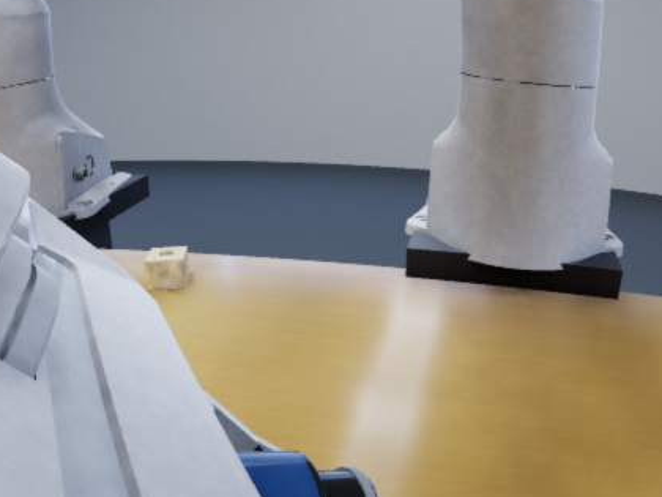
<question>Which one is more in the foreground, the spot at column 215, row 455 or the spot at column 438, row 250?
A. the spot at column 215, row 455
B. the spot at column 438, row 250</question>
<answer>A. the spot at column 215, row 455</answer>
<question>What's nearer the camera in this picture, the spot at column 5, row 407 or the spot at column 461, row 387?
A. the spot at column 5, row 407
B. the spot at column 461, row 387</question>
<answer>A. the spot at column 5, row 407</answer>
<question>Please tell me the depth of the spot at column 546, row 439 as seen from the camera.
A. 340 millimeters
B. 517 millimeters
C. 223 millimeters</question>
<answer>A. 340 millimeters</answer>
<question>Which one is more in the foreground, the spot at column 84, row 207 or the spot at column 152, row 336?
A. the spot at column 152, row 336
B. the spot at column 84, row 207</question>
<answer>A. the spot at column 152, row 336</answer>
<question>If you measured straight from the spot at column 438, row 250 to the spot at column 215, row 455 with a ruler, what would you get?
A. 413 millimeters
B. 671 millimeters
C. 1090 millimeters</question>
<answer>A. 413 millimeters</answer>
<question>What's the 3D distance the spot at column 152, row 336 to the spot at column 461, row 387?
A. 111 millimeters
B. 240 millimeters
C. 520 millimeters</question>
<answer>B. 240 millimeters</answer>
